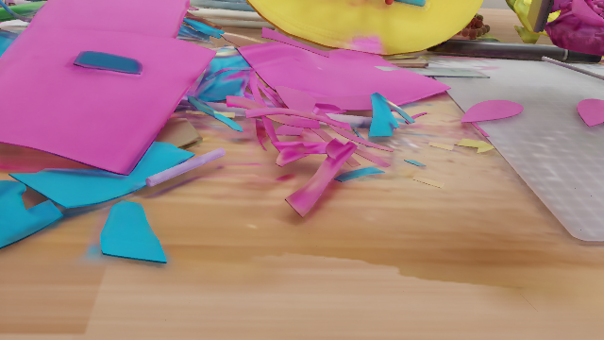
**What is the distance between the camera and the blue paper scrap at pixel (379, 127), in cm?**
38.0

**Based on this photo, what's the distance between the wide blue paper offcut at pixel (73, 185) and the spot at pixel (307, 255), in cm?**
10.9

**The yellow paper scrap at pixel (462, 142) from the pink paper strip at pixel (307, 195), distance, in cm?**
12.7

